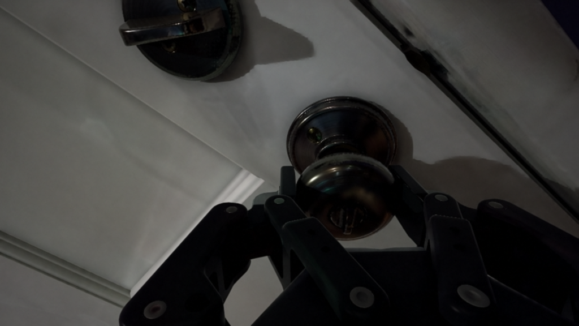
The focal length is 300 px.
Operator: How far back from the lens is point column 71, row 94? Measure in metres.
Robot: 0.215 m
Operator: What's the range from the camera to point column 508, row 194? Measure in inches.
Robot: 7.8 in
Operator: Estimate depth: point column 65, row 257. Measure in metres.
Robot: 0.345 m
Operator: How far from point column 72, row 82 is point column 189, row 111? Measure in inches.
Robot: 3.6 in
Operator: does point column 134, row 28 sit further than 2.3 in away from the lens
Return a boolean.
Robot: true
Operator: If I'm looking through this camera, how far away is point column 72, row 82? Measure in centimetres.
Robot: 20.9 cm
